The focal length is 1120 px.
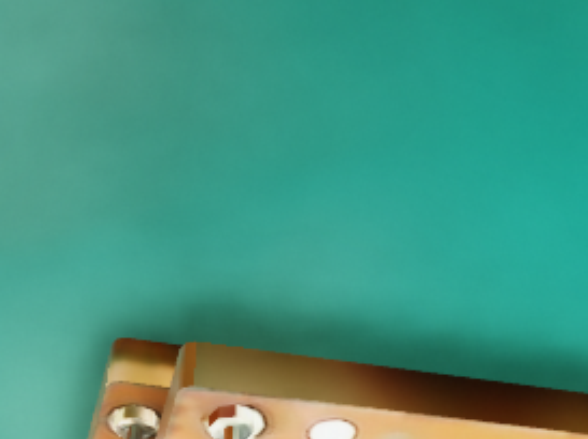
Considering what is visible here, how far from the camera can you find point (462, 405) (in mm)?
251

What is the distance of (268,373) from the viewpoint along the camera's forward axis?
0.244 m

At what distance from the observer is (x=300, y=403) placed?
0.796 feet

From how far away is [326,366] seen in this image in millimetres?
250

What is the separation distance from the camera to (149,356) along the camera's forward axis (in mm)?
267

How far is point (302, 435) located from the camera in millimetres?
250

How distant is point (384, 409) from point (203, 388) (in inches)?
1.56

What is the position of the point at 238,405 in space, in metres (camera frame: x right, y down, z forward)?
(-0.012, 0.039, 0.242)

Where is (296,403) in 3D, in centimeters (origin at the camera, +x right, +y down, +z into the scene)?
(0.1, 3.9, 24.2)

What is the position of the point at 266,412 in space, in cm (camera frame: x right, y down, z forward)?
(-0.6, 4.1, 24.4)

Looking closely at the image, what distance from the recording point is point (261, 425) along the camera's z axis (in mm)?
247

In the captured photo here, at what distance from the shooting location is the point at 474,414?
25.0 centimetres

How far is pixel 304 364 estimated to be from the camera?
0.815 feet
